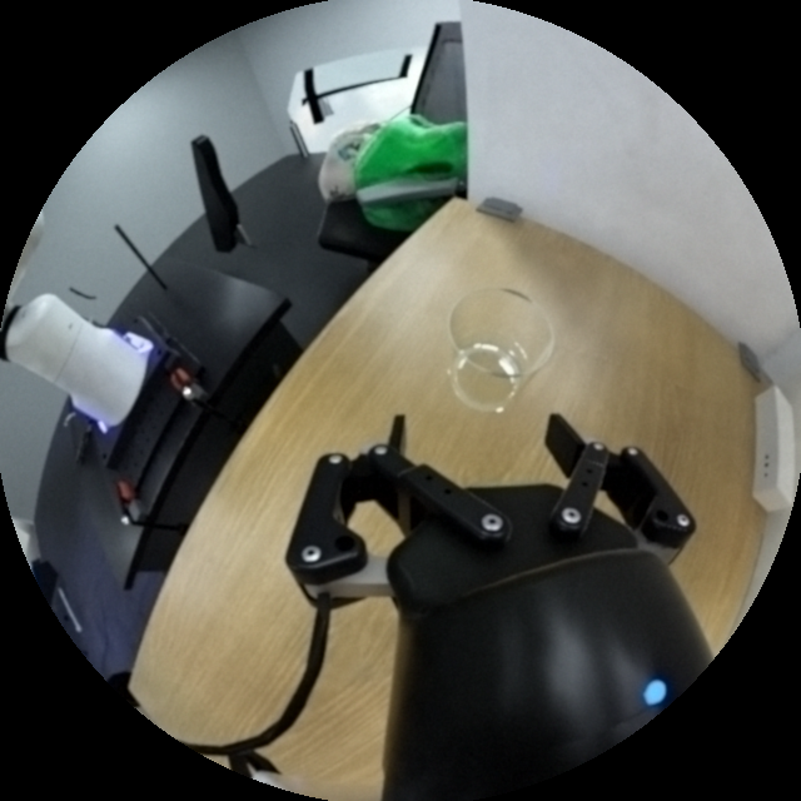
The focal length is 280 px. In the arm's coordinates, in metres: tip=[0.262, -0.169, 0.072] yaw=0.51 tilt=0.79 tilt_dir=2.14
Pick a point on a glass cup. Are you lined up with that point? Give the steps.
Glass cup: pixel (487, 364)
Where the gripper would land, going straight down: (464, 449)
Gap right in the image: about 0.027 m
Gap up in the image: about 0.082 m
Image right, in the arm's axes = (cos(yaw), sin(yaw)) = (cos(0.51), sin(0.51)) = (0.873, 0.488)
Image up, in the arm's axes = (-sin(yaw), cos(yaw)) = (-0.488, 0.873)
Move = gap right * image right + gap up * image up = 0.027 * (0.873, 0.488) + 0.082 * (-0.488, 0.873) = (-0.016, 0.085) m
Target = tip + move = (0.262, -0.169) + (-0.016, 0.085) = (0.246, -0.084) m
Distance to move = sqrt((-0.016)^2 + 0.085^2) = 0.086 m
Lined up (within 0.02 m)? 0.086 >= 0.02, so no
